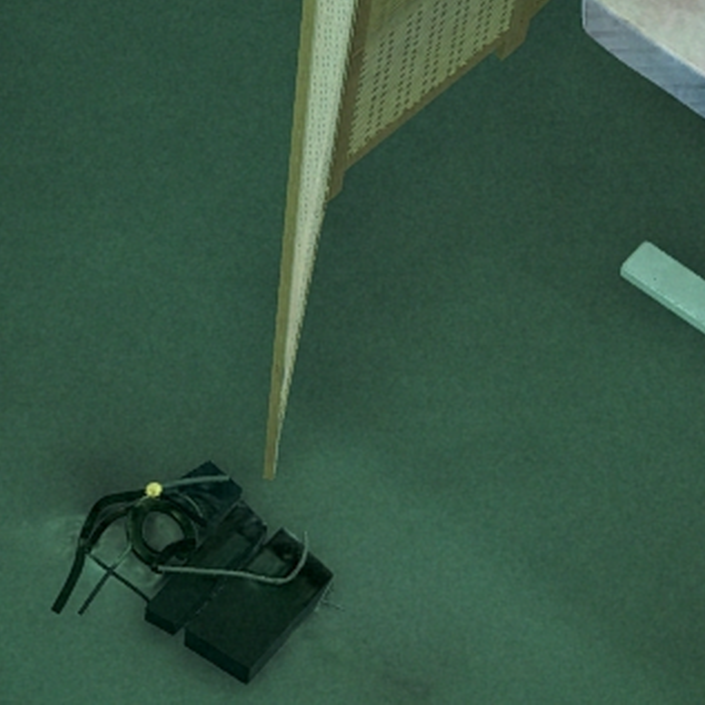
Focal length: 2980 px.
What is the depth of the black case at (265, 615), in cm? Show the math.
Actual size ≈ 11.2 cm
Edge pixels: (229, 582), (288, 635)
Apparent size = √((288 − 229)² + (635 − 582)²) = 79 px
Distance from the camera = focal length × actual size / apparent size = 2980 × 11.2 / 79 = 422.5 cm
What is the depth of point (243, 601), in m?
4.148
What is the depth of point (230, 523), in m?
4.232
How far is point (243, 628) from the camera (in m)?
4.124
